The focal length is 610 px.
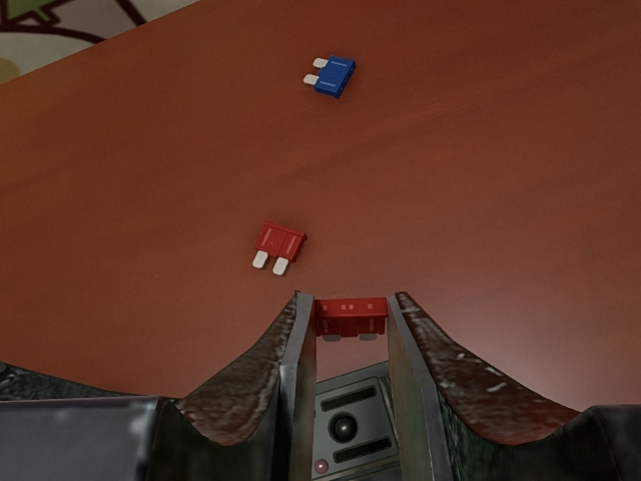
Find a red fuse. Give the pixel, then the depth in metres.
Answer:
(328, 322), 0.151 metres

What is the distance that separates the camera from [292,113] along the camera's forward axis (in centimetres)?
27.8

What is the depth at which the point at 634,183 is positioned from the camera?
0.738 ft

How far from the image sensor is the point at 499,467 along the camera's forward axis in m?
0.058

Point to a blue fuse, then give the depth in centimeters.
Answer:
(332, 72), 27.6 centimeters

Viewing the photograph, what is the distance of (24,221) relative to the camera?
293mm

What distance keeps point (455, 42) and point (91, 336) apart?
0.668 ft

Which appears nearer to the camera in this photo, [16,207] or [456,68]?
[456,68]

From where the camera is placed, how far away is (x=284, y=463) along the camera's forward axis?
0.283 ft

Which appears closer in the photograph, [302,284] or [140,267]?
[302,284]

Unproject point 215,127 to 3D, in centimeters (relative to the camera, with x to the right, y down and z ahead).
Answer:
(-4.9, -5.3, 28.6)

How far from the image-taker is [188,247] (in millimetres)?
263

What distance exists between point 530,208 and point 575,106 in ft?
0.160

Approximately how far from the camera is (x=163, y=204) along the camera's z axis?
27.6 cm

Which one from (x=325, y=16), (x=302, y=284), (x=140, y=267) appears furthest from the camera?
(x=325, y=16)

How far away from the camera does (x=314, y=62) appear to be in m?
0.283

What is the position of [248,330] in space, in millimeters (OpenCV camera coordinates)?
(-28, 35, 240)

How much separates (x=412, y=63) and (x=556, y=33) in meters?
0.062

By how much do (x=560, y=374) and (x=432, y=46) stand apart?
15.2 cm
